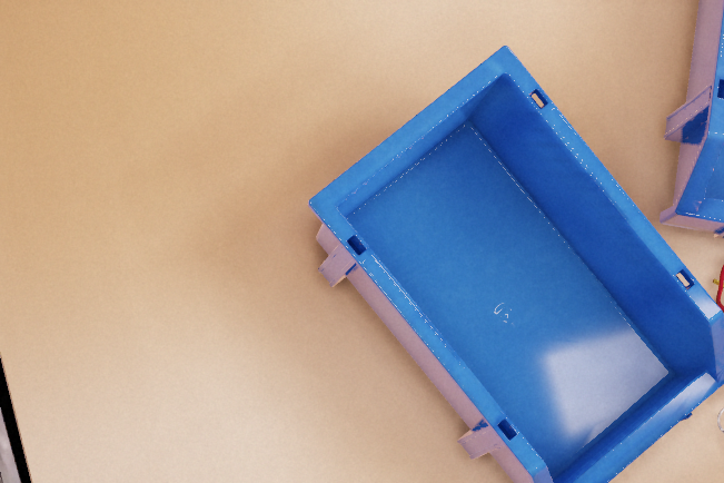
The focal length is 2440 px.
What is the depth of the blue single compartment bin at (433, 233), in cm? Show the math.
Actual size ≈ 24.7 cm
Edges: (393, 133), (647, 448)
Size in pixels = √((647 - 393)² + (448 - 133)²) = 405 px
Distance = focal length × actual size / size in pixels = 2440 × 24.7 / 405 = 148.8 cm
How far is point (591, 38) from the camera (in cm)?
156.6
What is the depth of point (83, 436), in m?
1.474
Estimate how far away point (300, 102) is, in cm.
152.6
